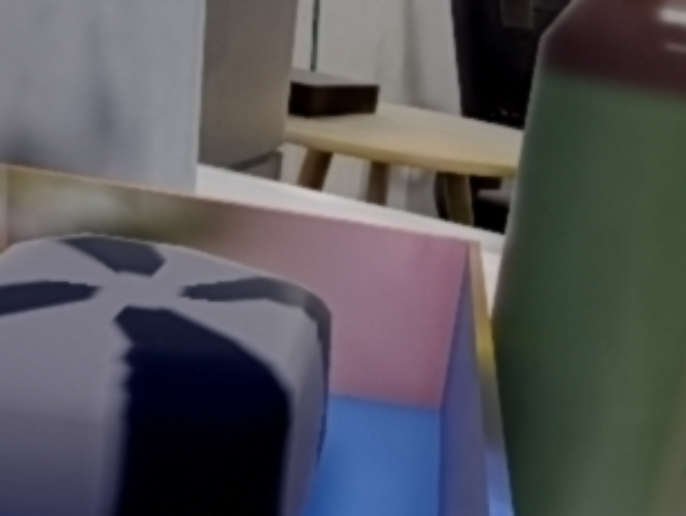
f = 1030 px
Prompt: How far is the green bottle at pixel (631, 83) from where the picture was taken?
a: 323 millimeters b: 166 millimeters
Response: b: 166 millimeters

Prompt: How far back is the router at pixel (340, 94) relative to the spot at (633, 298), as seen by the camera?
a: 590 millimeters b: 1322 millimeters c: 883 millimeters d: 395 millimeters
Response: b: 1322 millimeters

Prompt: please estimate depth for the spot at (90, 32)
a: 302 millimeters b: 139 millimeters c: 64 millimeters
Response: a: 302 millimeters

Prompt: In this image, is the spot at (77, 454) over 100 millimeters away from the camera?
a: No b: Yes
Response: b: Yes

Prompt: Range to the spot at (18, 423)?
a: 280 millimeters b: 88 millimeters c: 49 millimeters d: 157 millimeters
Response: d: 157 millimeters

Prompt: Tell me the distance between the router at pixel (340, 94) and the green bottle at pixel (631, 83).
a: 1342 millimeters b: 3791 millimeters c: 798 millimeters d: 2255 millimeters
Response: a: 1342 millimeters

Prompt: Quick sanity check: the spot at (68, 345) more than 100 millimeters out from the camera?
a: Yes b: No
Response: a: Yes

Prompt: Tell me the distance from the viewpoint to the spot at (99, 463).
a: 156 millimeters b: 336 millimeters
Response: a: 156 millimeters

